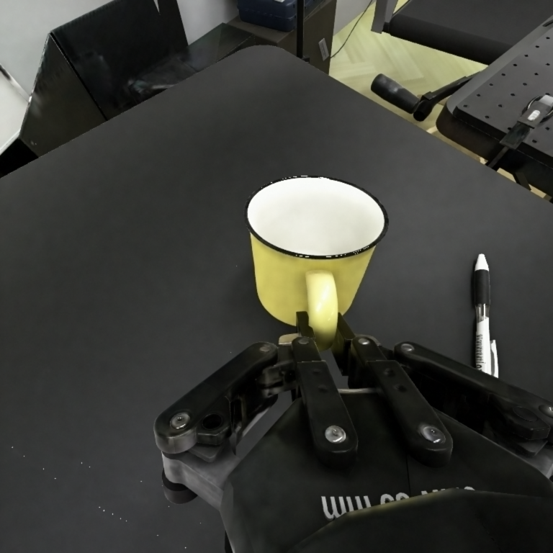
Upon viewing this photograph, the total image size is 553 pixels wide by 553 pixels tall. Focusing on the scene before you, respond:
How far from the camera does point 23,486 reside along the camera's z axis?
20.7 centimetres

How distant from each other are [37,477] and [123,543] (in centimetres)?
8.8

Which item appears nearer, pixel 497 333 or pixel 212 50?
pixel 497 333

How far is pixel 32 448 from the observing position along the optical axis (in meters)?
0.218

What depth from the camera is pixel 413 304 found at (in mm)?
248

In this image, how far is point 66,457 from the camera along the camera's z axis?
214mm

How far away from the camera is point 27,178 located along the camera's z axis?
34.6 centimetres

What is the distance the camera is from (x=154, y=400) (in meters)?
0.227

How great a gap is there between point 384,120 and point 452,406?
365 millimetres

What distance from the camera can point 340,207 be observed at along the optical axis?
215mm

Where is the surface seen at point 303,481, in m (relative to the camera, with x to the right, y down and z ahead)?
(0.007, 0.050, 0.065)

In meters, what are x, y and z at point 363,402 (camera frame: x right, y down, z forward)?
(0.030, 0.043, 0.090)

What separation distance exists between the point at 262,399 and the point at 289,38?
145.0 cm

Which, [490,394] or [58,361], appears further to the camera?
[58,361]

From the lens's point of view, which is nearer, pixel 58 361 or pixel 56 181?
pixel 58 361

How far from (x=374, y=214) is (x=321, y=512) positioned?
0.170 m

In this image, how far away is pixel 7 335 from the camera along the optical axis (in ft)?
0.850
